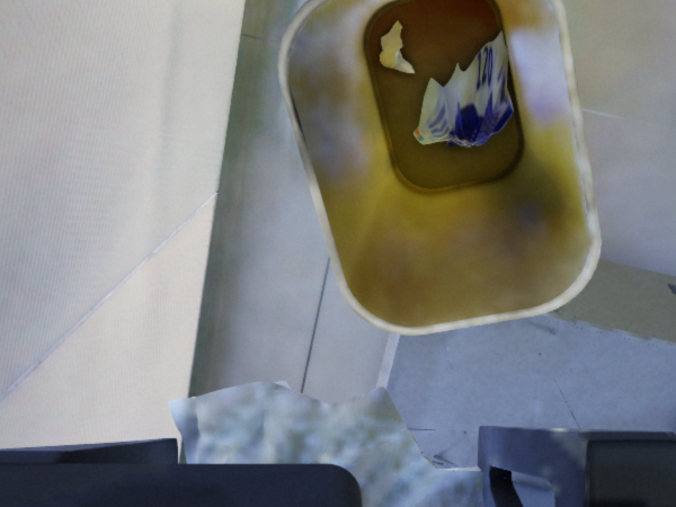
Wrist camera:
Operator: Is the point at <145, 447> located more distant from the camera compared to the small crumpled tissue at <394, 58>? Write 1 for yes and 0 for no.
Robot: 0
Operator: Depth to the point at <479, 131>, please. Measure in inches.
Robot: Around 30.4 in
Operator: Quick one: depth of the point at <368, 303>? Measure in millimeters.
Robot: Around 592 mm
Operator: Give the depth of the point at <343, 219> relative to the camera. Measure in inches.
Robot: Around 23.6 in
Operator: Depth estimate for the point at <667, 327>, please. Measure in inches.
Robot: Around 26.1 in
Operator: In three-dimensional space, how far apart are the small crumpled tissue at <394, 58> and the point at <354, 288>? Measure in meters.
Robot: Around 0.317 m
